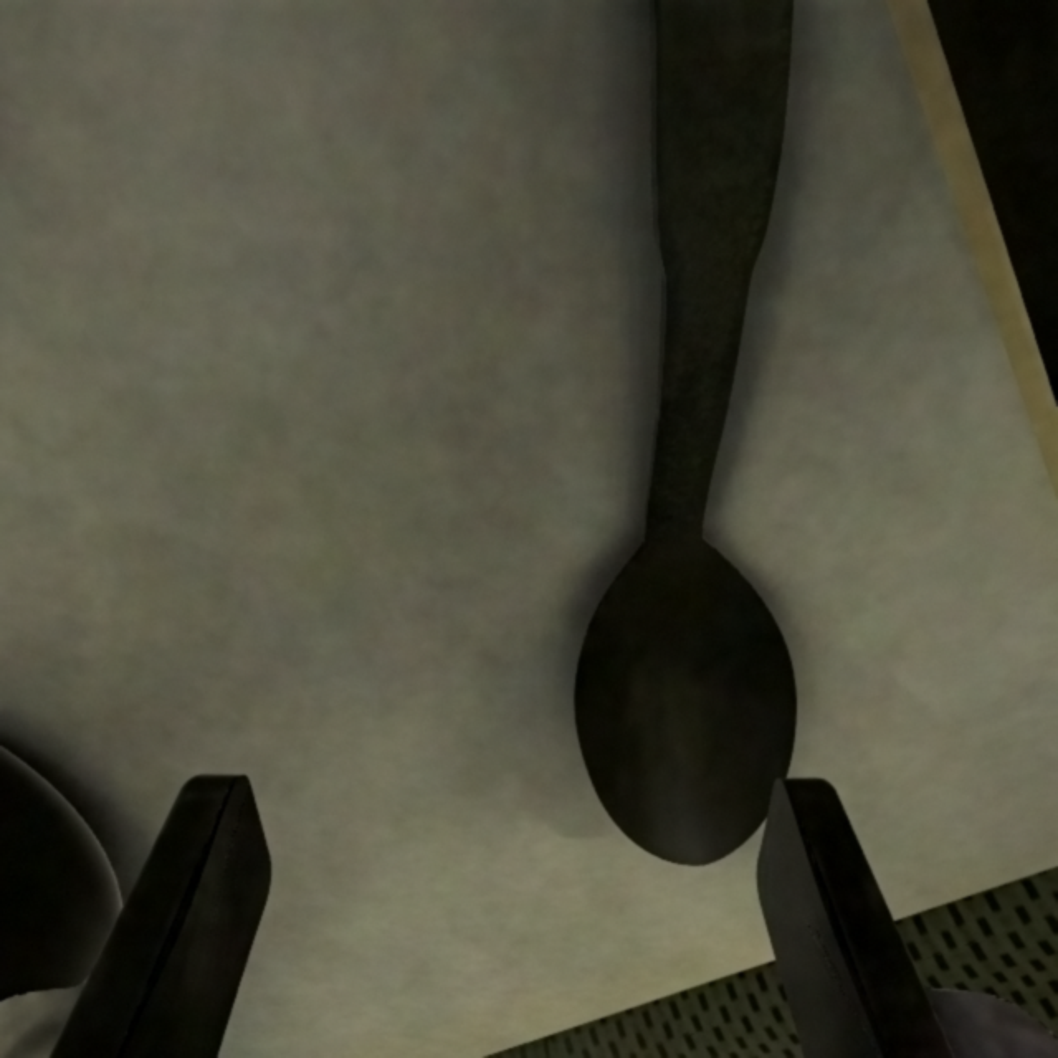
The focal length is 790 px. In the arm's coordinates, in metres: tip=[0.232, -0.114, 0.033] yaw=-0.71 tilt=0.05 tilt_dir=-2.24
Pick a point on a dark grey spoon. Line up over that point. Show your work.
Dark grey spoon: at (710, 749)
Spot straight below the gripper: (519, 427)
Error right in the image ≈ 0.059 m
Error up in the image ≈ -0.101 m
Image right, in the arm's axes = (cos(yaw), sin(yaw)) = (cos(-0.71), sin(-0.71)) = (0.758, -0.652)
Image up, in the arm's axes = (-sin(yaw), cos(yaw)) = (0.652, 0.758)
Move = error right × image right + error up × image up = 0.059 × (0.758, -0.652) + (-0.101) × (0.652, 0.758) = (-0.021, -0.115) m
New position = tip + move = (0.232, -0.114) + (-0.021, -0.115) = (0.211, -0.229) m
Length of the move = √((-0.021)² + (-0.115)²) = 0.117 m
Lined up to begin with (within 0.02 m)? 0.117 ≥ 0.02, so no
